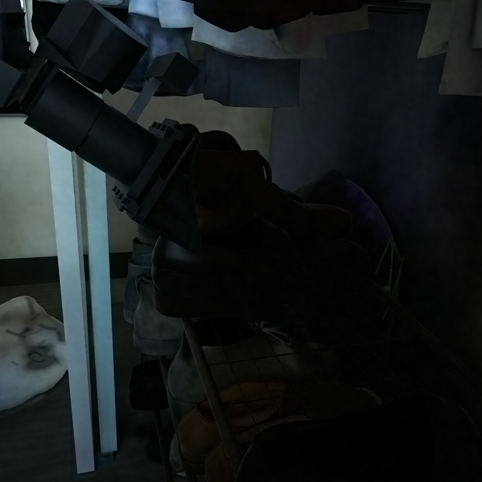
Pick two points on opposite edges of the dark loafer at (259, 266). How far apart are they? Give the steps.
True span ≈ 11.5 cm
Opposite edges: (252, 216), (265, 305)
Apparent span = √((265 - 252)² + (305 - 216)²) = 90 px
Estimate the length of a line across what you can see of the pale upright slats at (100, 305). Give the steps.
True span ≈ 3.5 cm
Opposite edges: (91, 306), (111, 305)
Apparent span = √((111 - 91)² + (306 - 305)²) = 20 px
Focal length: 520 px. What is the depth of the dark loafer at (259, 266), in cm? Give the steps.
Depth = focal length · true span / apparent span = 520 · 11.5 / 90 = 66.4 cm
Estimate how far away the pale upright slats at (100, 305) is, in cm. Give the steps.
Depth = focal length · true span / apparent span = 520 · 3.5 / 20 = 91.0 cm
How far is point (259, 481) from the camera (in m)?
0.32
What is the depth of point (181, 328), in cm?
86.6
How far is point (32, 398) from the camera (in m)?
1.24
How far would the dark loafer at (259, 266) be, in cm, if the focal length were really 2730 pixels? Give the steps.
Depth = focal length · true span / apparent span = 2730 · 11.5 / 90 = 348.8 cm
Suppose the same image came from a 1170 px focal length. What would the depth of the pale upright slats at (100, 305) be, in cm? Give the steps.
Depth = focal length · true span / apparent span = 1170 · 3.5 / 20 = 204.8 cm
